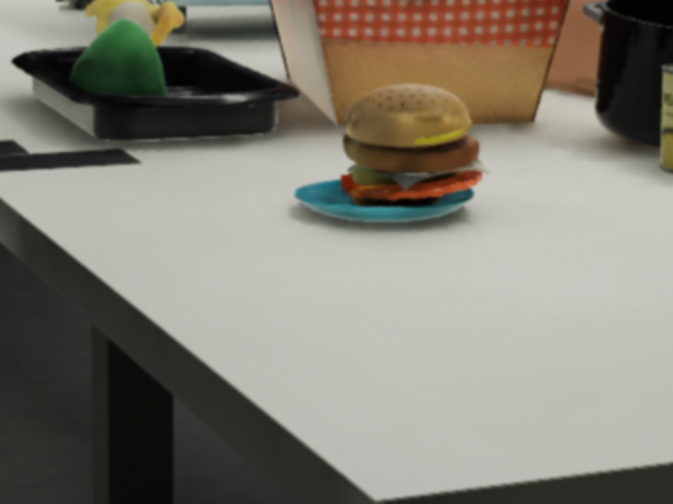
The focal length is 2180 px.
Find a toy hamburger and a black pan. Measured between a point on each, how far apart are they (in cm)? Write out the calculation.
Toy hamburger: pixel (402, 151), depth ~ 116.7 cm
Black pan: pixel (207, 98), depth ~ 138.8 cm
Offset in the image plane ~ 11.9 cm
Depth offset = 138.8 - 116.7 = 22.1 cm
Distance = sqrt(offset in the image plane**2 + depth offset**2) = sqrt(11.9**2 + 22.1**2) = 25.1 cm
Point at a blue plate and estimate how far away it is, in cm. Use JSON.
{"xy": [321, 202], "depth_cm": 117.2}
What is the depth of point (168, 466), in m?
2.51
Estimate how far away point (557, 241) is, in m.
1.14
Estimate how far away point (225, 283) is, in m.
1.04
